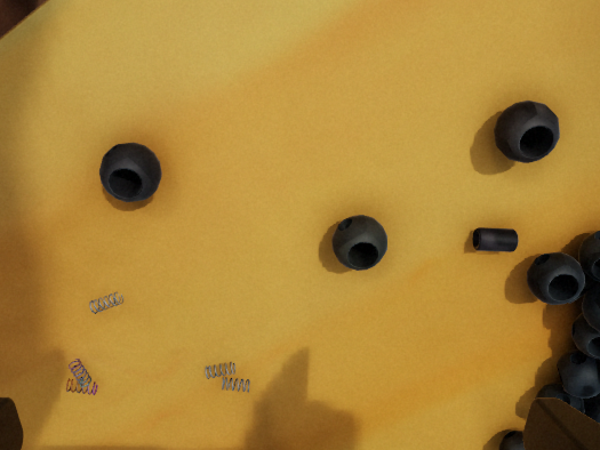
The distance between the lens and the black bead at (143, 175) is 17 centimetres.
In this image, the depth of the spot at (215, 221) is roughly 19 centimetres.
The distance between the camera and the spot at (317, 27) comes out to 16 centimetres.
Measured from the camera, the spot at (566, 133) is 18 centimetres away.
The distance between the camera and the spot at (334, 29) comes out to 16 centimetres.
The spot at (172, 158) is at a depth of 18 centimetres.
